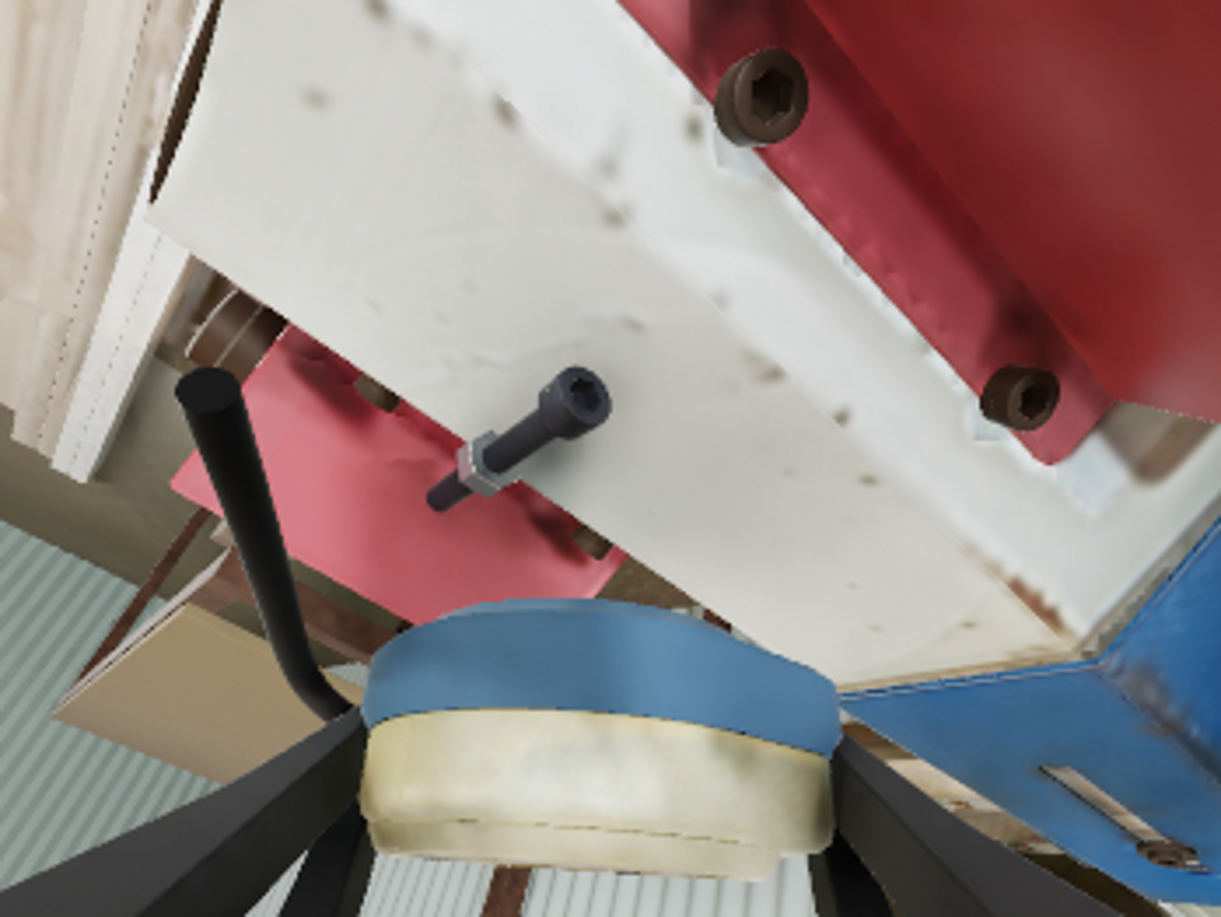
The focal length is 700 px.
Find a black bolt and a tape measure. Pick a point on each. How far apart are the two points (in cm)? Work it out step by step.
Black bolt: pixel (558, 407), depth: about 10.2 cm
Tape measure: pixel (495, 733), depth: about 7.7 cm
Difference across the image: about 3.9 cm
Depth difference = 10.2 - 7.7 = 2.5 cm
Total distance = sqrt(difference across the image^2 + depth difference^2) = sqrt(3.9^2 + 2.5^2) = 4.6 cm
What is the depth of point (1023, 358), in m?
0.106
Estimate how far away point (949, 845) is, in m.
0.069
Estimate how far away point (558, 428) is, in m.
0.105
